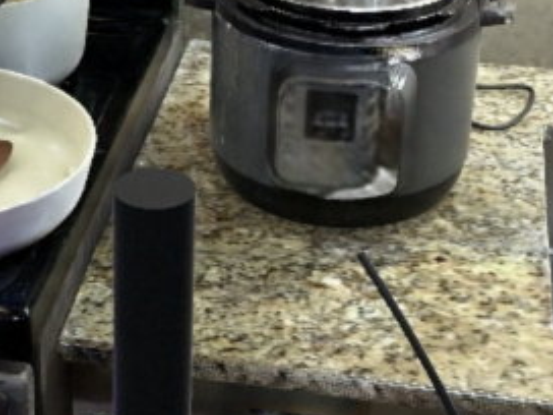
Camera-wise, the surface at (78, 133) or the surface at (131, 51), which is closer?
Answer: the surface at (78, 133)
Let me know the depth of the surface at (259, 200). Roughly is fine.
Answer: about 1.4m
Is the surface at (289, 80) nearer than 2m to the camera or not?
Answer: yep
What's the camera depth reading for the surface at (444, 9)? Roughly is fine.
Answer: about 1.3m
